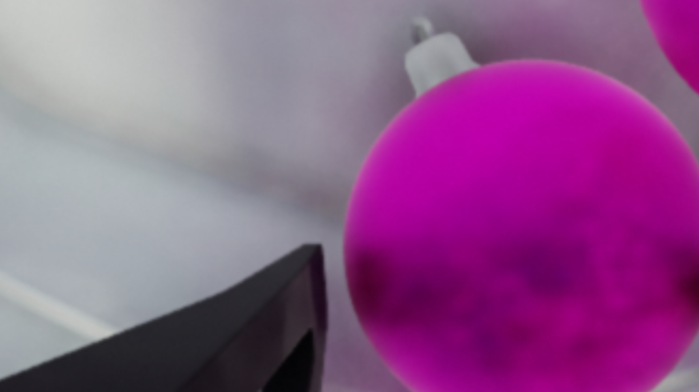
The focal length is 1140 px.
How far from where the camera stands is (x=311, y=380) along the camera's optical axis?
163 mm

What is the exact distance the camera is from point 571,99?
0.158 m

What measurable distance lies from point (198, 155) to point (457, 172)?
6.2cm

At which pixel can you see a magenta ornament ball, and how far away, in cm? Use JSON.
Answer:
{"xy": [502, 230], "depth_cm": 15.0}

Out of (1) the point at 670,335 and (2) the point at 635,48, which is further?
(2) the point at 635,48

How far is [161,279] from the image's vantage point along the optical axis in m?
0.182

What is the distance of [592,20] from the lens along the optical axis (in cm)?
18.5

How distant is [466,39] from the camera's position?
0.613ft

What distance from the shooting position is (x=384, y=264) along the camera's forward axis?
0.525 ft

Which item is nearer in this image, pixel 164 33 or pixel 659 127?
pixel 659 127

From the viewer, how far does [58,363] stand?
0.113 meters

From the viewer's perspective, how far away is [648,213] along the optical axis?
0.497 feet

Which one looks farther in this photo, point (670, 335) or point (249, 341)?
point (670, 335)

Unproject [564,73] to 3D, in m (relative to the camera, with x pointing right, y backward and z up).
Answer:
(0.031, -0.164, 0.018)

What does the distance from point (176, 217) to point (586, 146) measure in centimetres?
7.3

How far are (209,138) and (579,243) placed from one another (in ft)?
0.251

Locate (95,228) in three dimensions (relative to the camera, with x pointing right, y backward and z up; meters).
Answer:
(-0.039, -0.183, -0.005)
